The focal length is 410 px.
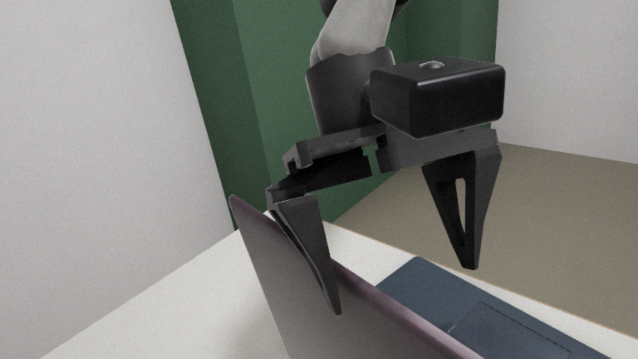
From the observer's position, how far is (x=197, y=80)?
67.89 inches

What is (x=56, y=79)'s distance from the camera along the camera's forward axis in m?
1.385

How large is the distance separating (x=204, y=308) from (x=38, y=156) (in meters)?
1.163

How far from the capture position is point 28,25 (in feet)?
4.250

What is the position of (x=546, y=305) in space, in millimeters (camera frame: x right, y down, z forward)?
(284, 157, 510)

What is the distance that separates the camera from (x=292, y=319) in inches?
14.99

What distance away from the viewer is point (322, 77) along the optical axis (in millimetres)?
238

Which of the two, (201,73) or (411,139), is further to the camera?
(201,73)

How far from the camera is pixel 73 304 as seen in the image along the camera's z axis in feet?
5.224

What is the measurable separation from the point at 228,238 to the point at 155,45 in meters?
1.183

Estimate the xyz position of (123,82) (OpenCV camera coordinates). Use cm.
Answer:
(-74.2, -36.7, 154.9)

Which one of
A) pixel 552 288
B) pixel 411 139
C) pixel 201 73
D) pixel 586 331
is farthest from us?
pixel 201 73

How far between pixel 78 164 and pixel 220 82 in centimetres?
60.2

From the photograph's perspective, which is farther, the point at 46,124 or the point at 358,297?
the point at 46,124

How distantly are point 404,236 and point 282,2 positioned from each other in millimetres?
1133

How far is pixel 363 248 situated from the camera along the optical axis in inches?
25.89

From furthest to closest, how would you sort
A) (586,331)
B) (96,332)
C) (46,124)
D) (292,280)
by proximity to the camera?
(46,124), (96,332), (586,331), (292,280)

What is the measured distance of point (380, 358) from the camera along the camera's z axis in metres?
0.265

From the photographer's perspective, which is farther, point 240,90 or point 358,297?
point 240,90

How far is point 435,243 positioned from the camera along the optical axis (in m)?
1.818

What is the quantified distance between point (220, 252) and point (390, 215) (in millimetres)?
1460

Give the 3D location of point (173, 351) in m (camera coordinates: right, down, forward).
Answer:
(-0.188, 0.222, 0.525)

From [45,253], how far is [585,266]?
6.635 ft
